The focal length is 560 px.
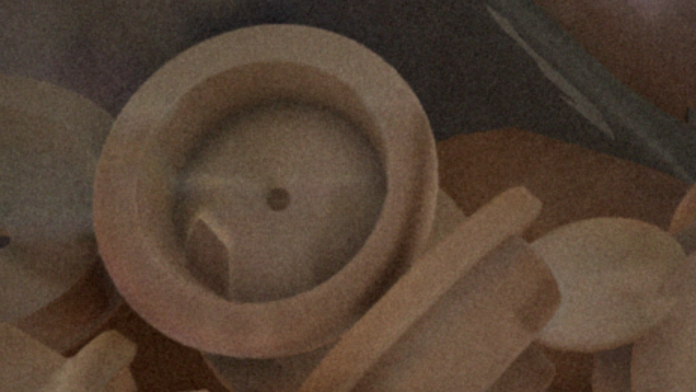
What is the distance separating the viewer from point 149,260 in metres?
0.122

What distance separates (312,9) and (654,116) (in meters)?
0.102

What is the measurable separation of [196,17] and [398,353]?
11.6 cm

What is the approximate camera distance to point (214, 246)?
14.0 centimetres

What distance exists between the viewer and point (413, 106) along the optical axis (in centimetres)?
12.6

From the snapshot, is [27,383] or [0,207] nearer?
[27,383]

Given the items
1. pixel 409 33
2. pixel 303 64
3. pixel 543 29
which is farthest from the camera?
pixel 409 33

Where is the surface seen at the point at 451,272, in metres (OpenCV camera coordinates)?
(0.018, 0.013, 0.096)

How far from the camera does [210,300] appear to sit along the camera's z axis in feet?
0.385

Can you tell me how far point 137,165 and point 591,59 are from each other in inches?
4.57

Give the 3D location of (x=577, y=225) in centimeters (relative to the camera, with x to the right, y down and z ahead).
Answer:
(5.1, 0.7, 12.3)

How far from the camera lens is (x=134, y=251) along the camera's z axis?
0.402 feet

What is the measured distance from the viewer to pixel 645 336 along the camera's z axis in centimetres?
9.8

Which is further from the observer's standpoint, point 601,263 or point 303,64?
point 303,64

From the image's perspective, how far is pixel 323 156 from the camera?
146 millimetres

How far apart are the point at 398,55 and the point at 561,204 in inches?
3.00

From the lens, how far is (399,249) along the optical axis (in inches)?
4.58
